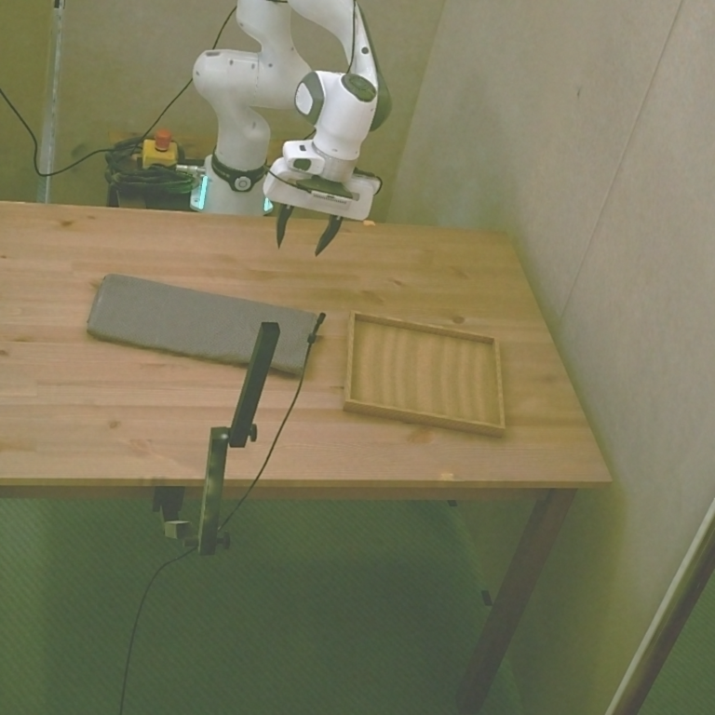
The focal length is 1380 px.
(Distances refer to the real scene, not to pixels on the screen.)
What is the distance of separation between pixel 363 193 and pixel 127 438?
0.64 meters

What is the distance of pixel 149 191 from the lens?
3066 mm

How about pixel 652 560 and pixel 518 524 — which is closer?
pixel 652 560

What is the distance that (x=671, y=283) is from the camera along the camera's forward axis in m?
2.35

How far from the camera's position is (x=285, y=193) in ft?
8.26

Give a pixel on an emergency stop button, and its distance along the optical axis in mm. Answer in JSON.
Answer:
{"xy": [168, 160], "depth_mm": 3105}

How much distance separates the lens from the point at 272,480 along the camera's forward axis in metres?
2.29

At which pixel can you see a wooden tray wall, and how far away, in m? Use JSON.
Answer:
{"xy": [499, 412], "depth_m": 2.491}

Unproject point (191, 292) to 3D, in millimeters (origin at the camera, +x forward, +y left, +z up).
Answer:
(2573, 310, 121)

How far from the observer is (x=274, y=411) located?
240.7 cm

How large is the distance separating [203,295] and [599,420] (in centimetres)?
78.1

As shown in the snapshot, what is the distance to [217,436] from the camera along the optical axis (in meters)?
1.96

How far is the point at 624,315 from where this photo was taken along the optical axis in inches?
99.47

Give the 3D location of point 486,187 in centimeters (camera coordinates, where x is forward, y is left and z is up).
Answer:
(312.5, -29.2, 38.5)

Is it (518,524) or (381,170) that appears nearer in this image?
(518,524)

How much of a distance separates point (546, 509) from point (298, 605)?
76.9cm

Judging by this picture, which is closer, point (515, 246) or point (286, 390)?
point (286, 390)

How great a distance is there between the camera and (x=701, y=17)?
2.29 meters

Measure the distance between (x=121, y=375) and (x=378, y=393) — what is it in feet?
1.50
